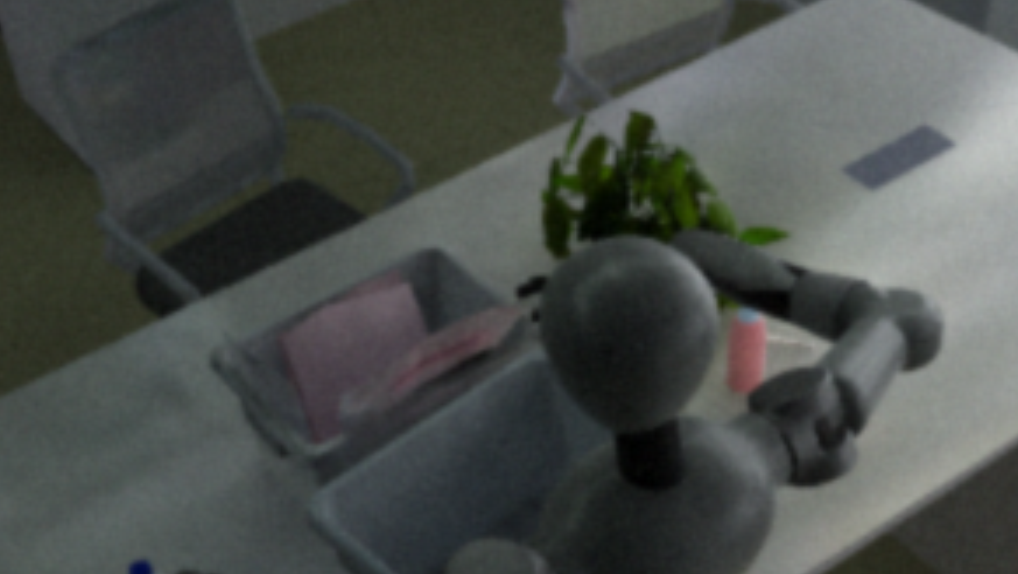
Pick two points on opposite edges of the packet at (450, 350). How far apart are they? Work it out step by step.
Physical size ≈ 32.2 cm
Endpoints: (340, 410), (531, 307)
Size in pixels = √((531 − 340)² + (410 − 307)²) = 217 px
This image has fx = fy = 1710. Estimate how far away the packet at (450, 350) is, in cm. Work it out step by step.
Depth = focal length × physical size / size in pixels = 1710 × 32.2 / 217 = 253.7 cm
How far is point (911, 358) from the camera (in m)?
2.248
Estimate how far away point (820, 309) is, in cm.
230.4
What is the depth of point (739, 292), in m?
2.380
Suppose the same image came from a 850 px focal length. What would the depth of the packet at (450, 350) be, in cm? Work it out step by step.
Depth = focal length × physical size / size in pixels = 850 × 32.2 / 217 = 126.1 cm
